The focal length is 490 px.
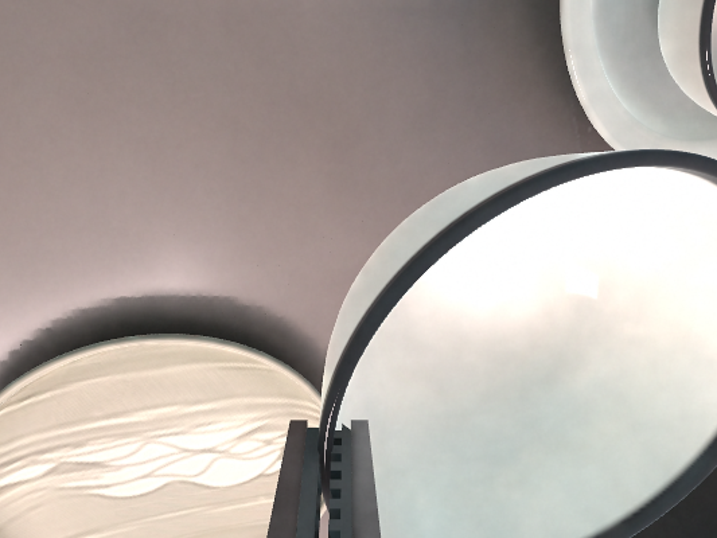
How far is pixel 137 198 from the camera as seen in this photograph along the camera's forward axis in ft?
0.722

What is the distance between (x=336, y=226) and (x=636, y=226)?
14.8cm

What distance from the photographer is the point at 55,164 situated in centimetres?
20.5

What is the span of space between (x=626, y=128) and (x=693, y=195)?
143 mm

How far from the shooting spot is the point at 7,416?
236 millimetres

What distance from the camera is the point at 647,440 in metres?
0.145

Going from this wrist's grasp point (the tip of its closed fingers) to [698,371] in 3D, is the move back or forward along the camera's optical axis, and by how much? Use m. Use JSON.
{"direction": "forward", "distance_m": 0.034}

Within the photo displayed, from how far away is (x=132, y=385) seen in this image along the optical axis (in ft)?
0.825

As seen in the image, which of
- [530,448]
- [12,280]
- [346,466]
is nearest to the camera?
[346,466]

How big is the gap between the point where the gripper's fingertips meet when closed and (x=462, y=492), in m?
0.064

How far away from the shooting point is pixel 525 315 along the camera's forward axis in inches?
6.27

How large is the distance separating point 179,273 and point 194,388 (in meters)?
0.065

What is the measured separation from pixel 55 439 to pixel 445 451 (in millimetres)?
212

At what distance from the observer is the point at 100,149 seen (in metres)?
0.207

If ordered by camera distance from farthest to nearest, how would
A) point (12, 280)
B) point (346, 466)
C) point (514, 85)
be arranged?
point (514, 85) → point (12, 280) → point (346, 466)

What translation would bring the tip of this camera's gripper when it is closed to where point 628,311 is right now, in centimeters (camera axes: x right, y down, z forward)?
(8.7, -2.5, 4.5)

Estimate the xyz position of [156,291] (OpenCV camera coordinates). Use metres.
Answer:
(-0.100, 0.011, 0.241)

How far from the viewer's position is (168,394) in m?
0.260

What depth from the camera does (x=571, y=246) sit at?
14.6 cm

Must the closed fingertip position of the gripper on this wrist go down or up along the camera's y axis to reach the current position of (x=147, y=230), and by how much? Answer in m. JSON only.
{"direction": "up", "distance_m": 0.055}

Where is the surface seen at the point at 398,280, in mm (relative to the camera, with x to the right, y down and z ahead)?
(7, 2, 83)

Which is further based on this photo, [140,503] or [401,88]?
[140,503]

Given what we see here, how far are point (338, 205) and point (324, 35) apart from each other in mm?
77

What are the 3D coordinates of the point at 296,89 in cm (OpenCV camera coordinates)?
(-2.7, -8.0, 21.8)

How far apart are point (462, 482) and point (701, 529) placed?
1.183 feet

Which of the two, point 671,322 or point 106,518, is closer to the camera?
point 671,322

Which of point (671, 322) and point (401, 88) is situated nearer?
point (671, 322)
